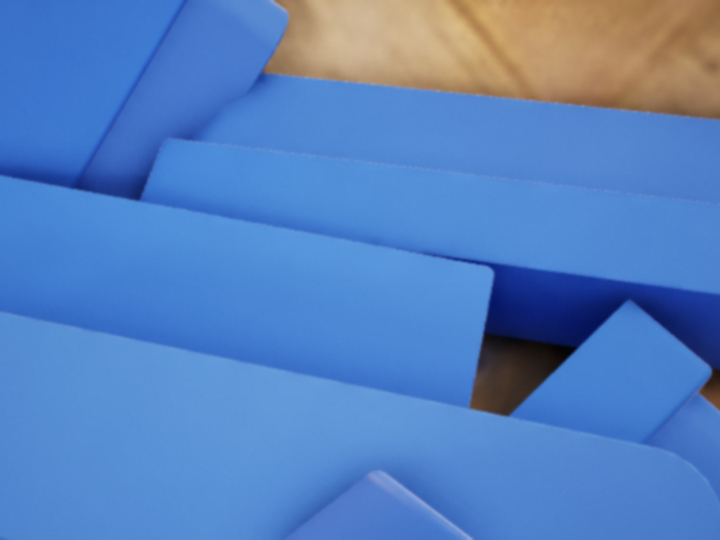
the point at (x=557, y=421) distance from lens = 143 mm
deeper object, the point at (x=599, y=303) vs the point at (x=627, y=485) = The point at (x=599, y=303)
the point at (x=314, y=465) range from camera = 106 mm
